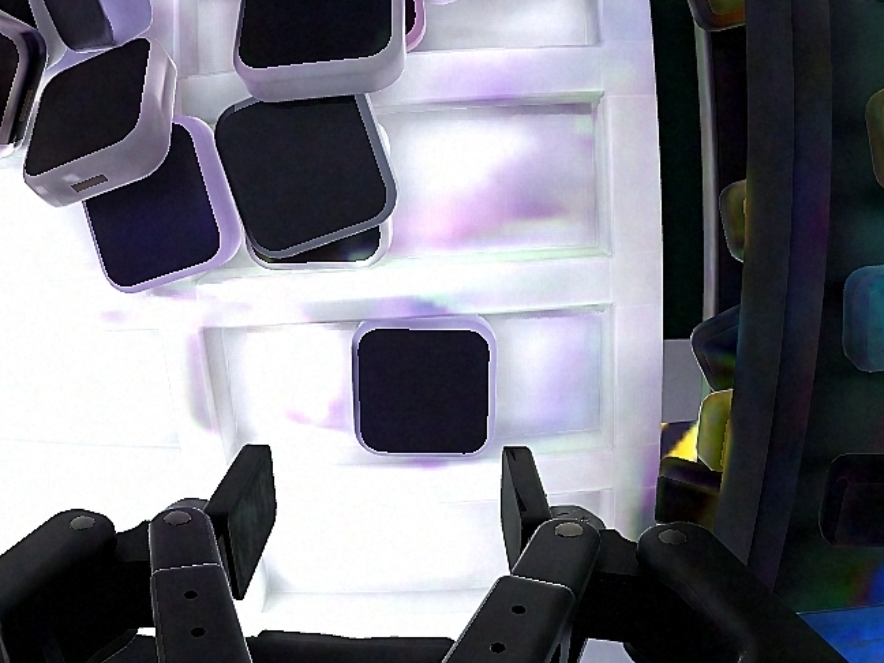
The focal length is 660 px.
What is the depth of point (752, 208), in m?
0.16
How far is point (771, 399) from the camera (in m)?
0.14
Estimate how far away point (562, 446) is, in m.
0.22
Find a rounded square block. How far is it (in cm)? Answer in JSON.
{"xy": [302, 199], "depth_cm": 18.5}
